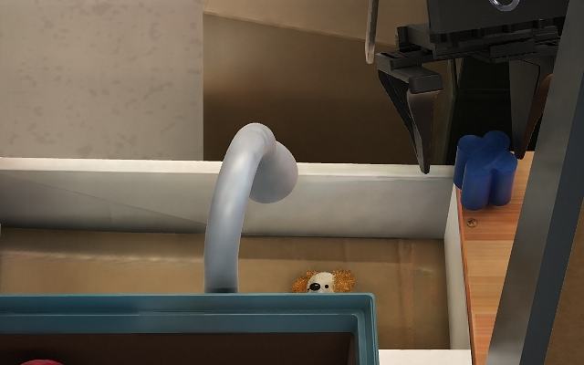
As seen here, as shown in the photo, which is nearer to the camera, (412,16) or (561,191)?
(561,191)

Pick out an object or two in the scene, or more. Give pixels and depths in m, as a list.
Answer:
- blue block (484, 183): 1.373 m
- grey faucet (251, 163): 1.142 m

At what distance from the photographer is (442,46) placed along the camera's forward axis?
127.7 centimetres

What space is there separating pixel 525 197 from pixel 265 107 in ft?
2.956

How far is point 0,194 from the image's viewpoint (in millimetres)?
1437

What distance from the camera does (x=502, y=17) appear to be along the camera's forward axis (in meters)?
1.225

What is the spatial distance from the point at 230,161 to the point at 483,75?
24.20 inches

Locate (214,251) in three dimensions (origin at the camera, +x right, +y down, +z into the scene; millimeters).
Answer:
(-43, 39, 1142)

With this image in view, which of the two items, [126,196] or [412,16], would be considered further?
[412,16]

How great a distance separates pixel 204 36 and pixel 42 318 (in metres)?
0.808

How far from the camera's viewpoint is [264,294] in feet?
3.768

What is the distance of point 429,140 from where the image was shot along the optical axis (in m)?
1.345

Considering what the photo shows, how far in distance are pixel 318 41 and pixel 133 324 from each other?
0.781m

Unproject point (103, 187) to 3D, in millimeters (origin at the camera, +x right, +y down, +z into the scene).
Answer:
(-132, 4, 1431)

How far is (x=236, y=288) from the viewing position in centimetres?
117.4

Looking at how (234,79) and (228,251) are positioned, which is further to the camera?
(234,79)

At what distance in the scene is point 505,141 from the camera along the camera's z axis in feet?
4.535

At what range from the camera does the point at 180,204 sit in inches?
57.07
